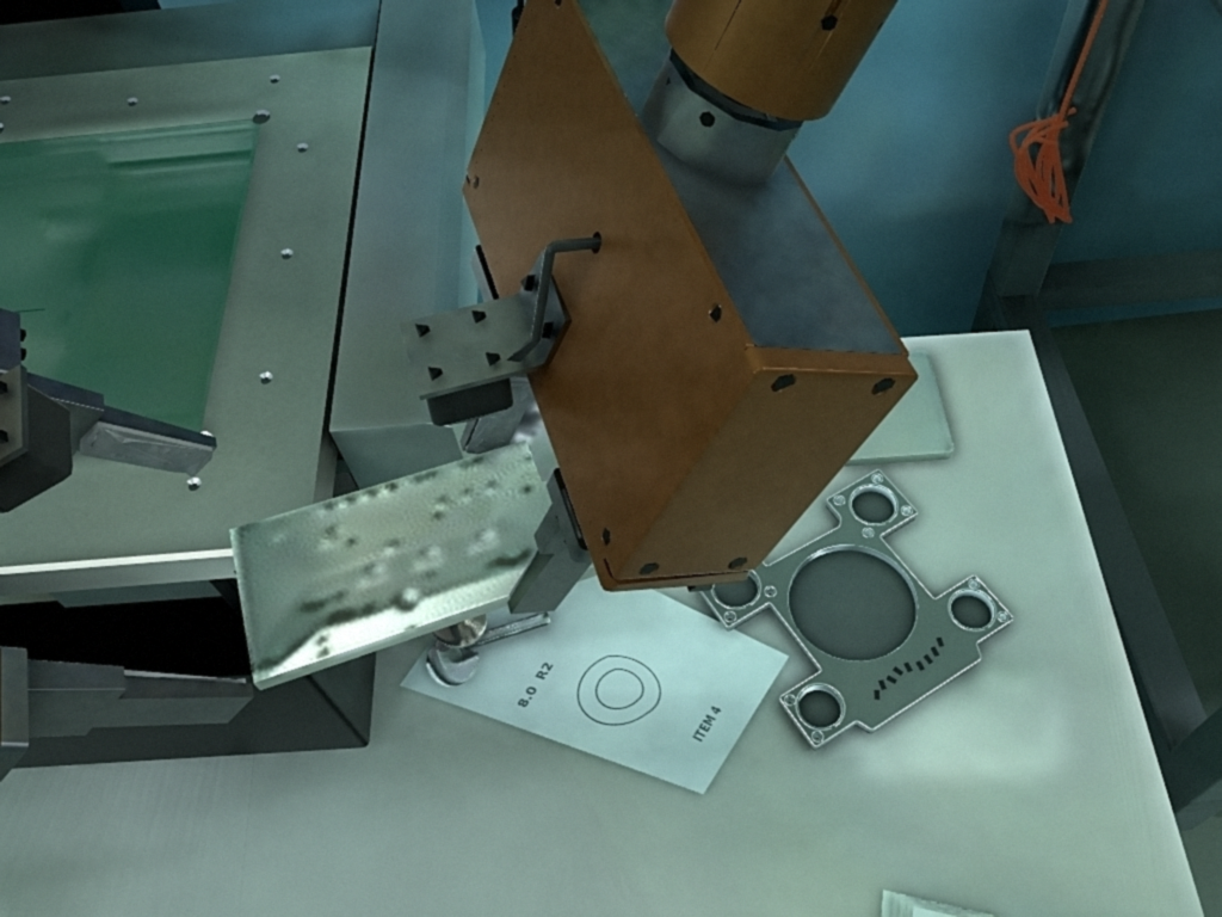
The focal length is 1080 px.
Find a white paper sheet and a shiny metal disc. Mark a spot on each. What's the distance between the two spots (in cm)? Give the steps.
White paper sheet: at (684, 714), depth ≈ 66.5 cm
Shiny metal disc: at (451, 666), depth ≈ 68.7 cm
Difference across the image ≈ 14.8 cm
Depth difference = 68.7 - 66.5 = 2.2 cm
Straight-line distance = √(difference across the image² + depth difference²) = √(14.8² + 2.2²) = 15.0 cm
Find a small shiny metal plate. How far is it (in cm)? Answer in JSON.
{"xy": [445, 535], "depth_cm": 37.2}
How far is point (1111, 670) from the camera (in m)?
0.663
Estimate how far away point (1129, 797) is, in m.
0.622
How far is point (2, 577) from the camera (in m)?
0.483
